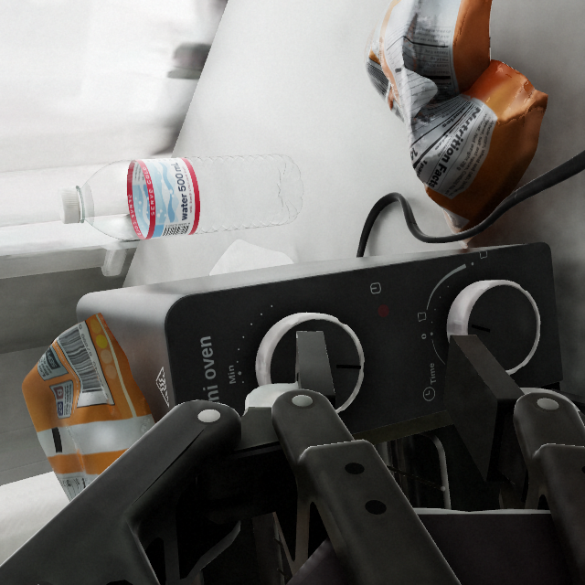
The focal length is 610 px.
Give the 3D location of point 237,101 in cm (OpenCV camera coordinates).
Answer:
(-5.5, -19.1, 61.6)

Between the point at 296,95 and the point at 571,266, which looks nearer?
the point at 571,266

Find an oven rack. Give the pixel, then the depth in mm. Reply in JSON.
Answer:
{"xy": [447, 499], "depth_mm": 289}

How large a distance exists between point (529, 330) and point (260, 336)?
0.119 meters

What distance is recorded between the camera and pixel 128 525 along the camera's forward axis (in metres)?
0.087

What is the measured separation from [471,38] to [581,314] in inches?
5.77

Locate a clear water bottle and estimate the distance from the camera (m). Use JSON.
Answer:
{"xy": [196, 197], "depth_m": 0.474}

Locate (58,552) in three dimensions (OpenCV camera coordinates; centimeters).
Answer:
(-3.1, 3.4, 8.1)

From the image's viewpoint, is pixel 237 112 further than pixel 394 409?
Yes

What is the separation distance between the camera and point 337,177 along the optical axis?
0.480 meters

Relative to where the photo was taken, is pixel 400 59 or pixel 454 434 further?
pixel 454 434

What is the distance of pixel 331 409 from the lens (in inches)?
4.70

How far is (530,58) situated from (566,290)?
0.120 m

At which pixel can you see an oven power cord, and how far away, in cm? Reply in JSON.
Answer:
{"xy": [570, 166], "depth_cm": 24.8}

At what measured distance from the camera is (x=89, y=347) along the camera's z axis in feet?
0.829

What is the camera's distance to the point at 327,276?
0.253 m

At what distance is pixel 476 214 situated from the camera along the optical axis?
0.314 metres

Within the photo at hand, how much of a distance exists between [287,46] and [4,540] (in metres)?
0.652

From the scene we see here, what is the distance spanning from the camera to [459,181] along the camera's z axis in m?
0.302

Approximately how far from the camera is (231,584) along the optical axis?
0.251m
